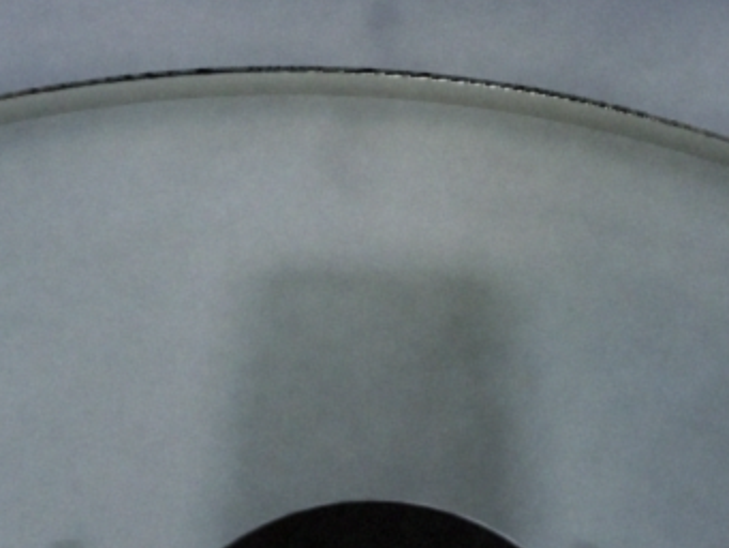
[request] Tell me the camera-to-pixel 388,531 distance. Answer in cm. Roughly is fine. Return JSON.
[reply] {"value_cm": 10}
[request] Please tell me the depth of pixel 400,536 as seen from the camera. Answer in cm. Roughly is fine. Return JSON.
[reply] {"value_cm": 10}
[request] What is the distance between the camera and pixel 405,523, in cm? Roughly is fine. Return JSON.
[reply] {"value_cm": 10}
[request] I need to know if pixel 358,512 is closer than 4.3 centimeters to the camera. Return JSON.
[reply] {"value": false}
